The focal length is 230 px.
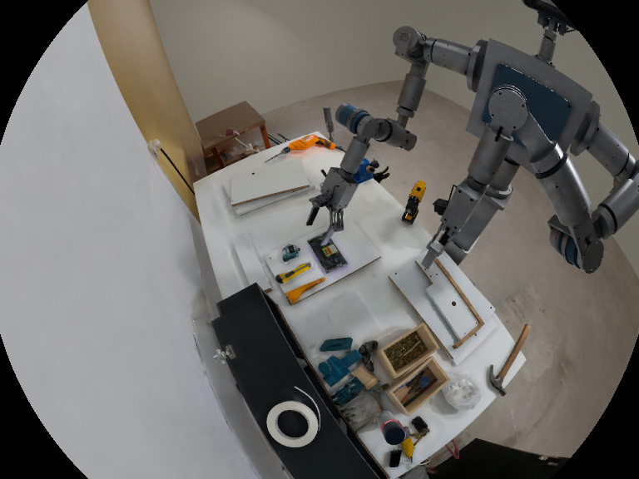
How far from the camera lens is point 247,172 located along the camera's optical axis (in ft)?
3.782

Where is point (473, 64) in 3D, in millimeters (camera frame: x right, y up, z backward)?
(377, 427, -352)

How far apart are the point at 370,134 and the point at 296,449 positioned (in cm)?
77.4

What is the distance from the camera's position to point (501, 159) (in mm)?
242

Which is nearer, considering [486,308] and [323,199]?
[323,199]

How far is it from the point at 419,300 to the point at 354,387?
1.194 feet

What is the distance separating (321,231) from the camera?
935 millimetres

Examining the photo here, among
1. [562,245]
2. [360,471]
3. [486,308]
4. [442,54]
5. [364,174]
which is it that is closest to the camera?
[562,245]

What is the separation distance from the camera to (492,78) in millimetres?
335

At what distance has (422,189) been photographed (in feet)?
2.681

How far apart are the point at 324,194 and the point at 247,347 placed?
455mm

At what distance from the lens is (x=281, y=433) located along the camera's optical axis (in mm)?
392

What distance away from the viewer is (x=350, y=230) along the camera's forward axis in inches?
36.43

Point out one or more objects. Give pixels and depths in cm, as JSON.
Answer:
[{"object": "large white board", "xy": [412, 280], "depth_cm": 76.5}, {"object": "yellow cordless drill", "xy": [417, 196], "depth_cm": 79.8}, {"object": "yellow utility knife", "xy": [282, 277], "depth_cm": 81.8}, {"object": "orange corded drill", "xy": [307, 140], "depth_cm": 125.7}]

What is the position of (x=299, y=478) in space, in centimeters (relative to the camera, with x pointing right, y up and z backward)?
(-4.8, -56.2, -32.7)

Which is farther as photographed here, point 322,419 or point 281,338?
point 281,338

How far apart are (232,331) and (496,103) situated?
727 mm

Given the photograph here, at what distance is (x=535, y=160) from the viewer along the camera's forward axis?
0.218 m
